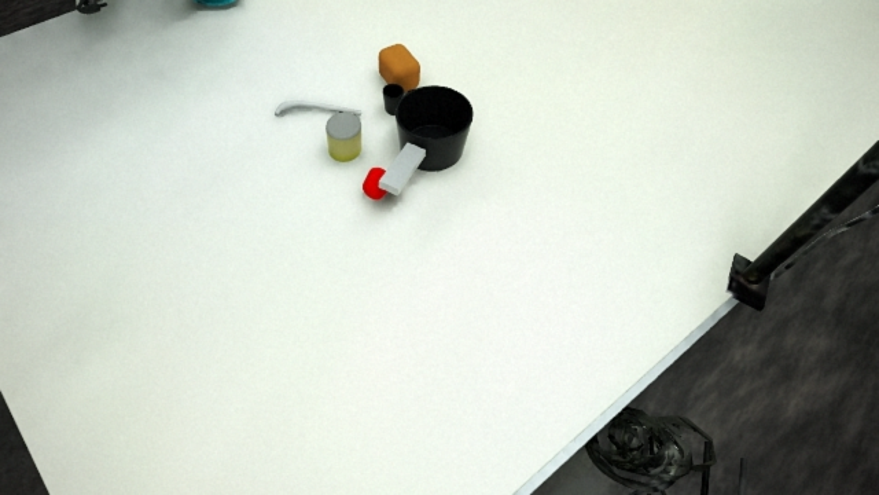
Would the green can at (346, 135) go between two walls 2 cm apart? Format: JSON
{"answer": false}
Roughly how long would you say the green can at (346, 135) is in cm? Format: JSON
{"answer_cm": 6.3}
